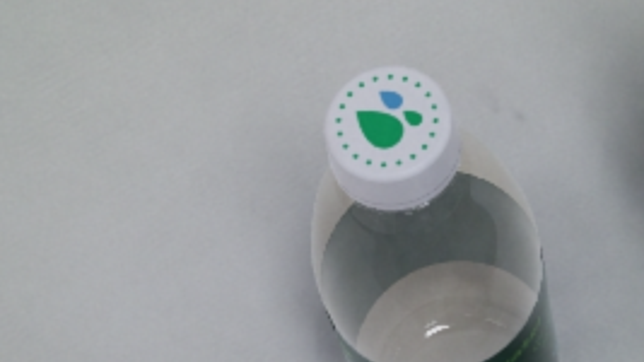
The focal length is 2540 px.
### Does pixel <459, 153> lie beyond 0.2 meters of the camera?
yes

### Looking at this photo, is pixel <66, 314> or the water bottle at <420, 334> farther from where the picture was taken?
pixel <66, 314>

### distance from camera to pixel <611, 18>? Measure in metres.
0.821

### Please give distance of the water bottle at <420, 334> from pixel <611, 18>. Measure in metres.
0.204

